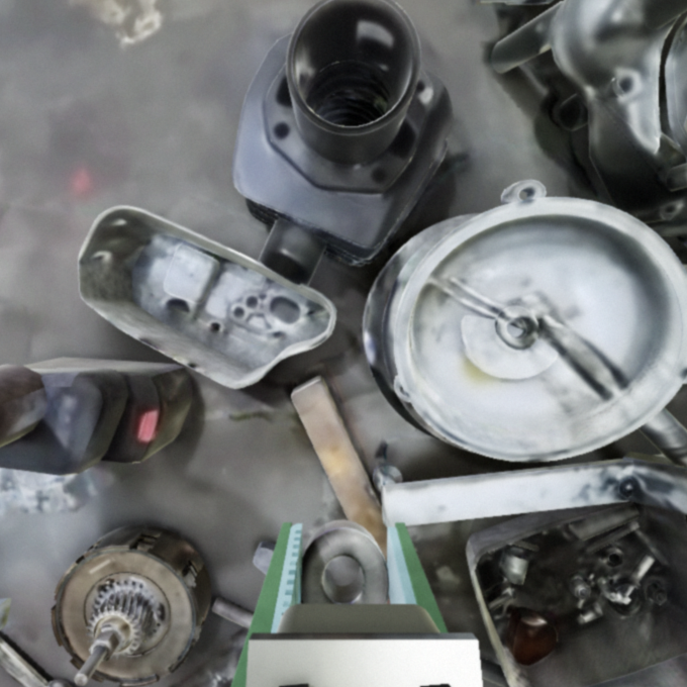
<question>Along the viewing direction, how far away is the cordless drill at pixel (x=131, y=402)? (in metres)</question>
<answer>~0.28 m.</answer>
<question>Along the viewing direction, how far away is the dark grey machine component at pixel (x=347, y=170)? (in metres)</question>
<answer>~0.24 m.</answer>
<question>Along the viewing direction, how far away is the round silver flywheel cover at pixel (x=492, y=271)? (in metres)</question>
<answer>~0.22 m.</answer>
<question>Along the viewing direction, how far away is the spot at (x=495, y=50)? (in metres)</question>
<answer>~0.30 m.</answer>
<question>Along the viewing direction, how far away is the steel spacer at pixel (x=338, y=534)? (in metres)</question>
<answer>~0.14 m.</answer>
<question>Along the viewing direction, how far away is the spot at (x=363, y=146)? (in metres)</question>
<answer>~0.21 m.</answer>
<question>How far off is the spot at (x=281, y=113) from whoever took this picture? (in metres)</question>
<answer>~0.24 m.</answer>
